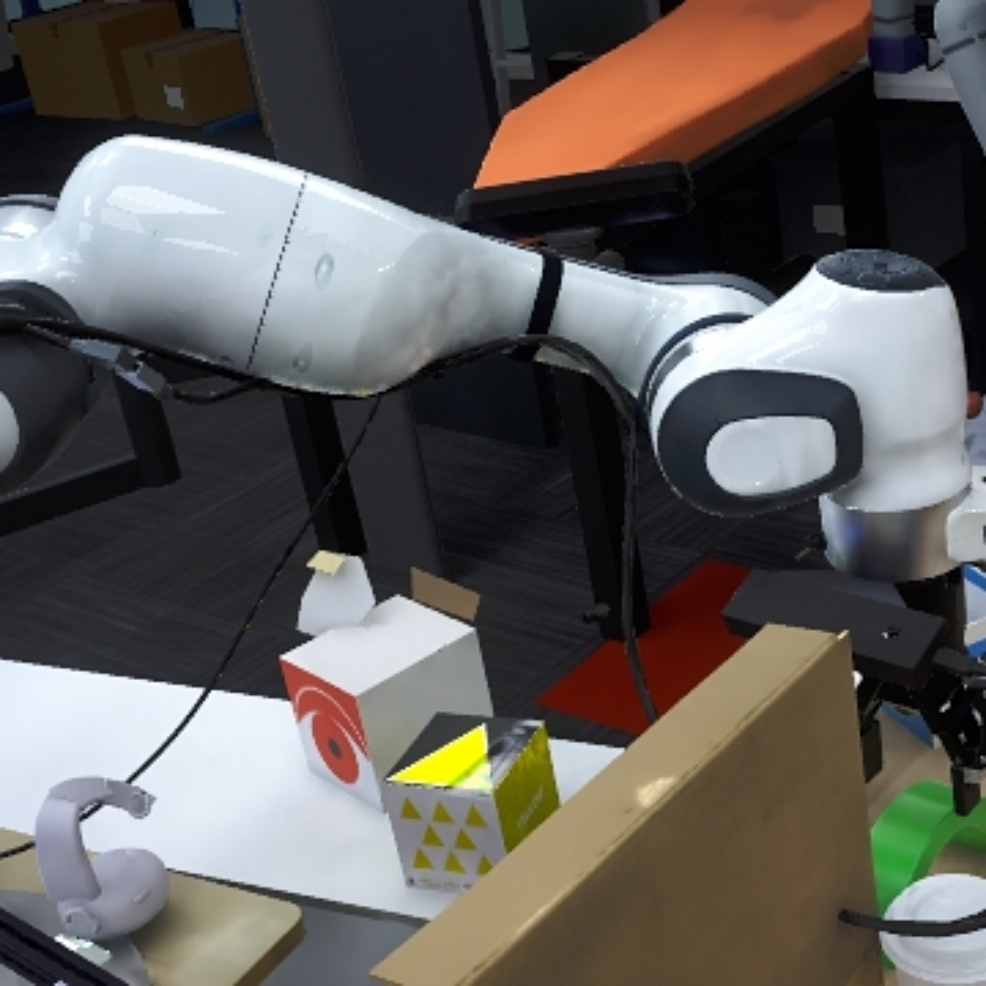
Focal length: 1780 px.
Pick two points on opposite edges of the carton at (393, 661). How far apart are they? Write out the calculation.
Actual size ≈ 25.9 cm
Edge pixels: (354, 796), (420, 570)
Size in pixels = sqrt((420 - 354)^2 + (796 - 570)^2) = 235 px
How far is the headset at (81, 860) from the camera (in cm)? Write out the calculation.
Actual size ≈ 8.4 cm
Edge pixels: (38, 868), (145, 849)
Size in pixels = sqrt((145 - 38)^2 + (868 - 849)^2) = 109 px
Distance = focal length * actual size / size in pixels = 1780 * 8.4 / 109 = 137.2 cm
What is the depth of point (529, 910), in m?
0.74
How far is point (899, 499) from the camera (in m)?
0.99
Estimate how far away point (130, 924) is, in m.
1.34
